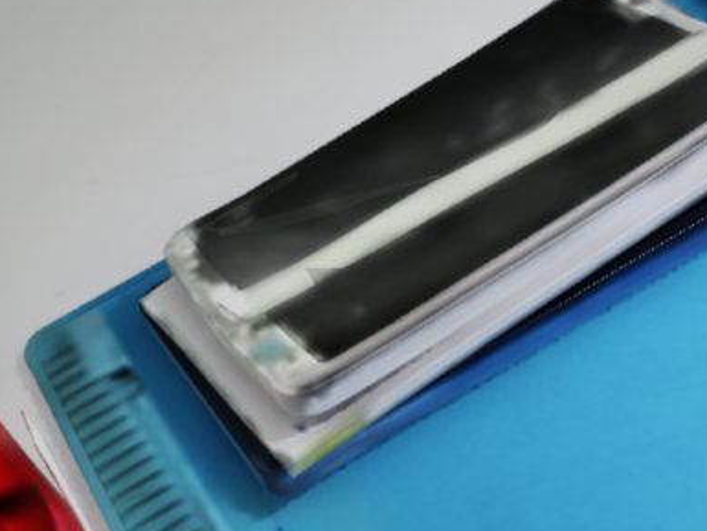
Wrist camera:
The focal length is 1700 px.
Tell me the distance from the viewpoint to the flat rectangular slab located at column 280, row 434.
(a) 41.6 cm
(b) 89.4 cm
(c) 19.4 cm
(d) 9.0 cm
Answer: a
Can you estimate how far the phone located at column 437, row 204 is from the flat rectangular slab located at column 280, row 434?
(a) 7.5 cm
(b) 12.0 cm
Answer: a
Tell me the distance between the surface at column 581, row 147 and the surface at column 652, row 138. Answer in centimetres.
Answer: 1.8 cm
Can you estimate how far the surface at column 452, row 168 is from the surface at column 333, row 320?
(a) 5.9 cm
(b) 1.7 cm
(c) 3.2 cm
Answer: a
What is the Euclidean distance between the surface at column 300, row 416 and the surface at column 414, row 103?
(a) 17.7 cm
(b) 10.6 cm
Answer: b
How far off is the phone located at column 437, row 204 from whoever took this picture?
(a) 84.6 cm
(b) 44.4 cm
Answer: b
Compute the depth of the surface at column 414, row 103 in camera coordinates.
(a) 47.8 cm
(b) 26.8 cm
Answer: a
How far away does the surface at column 452, row 168 sit from the point where this was shot?
(a) 22.8 cm
(b) 45.3 cm
(c) 180.0 cm
(d) 90.3 cm
Answer: b
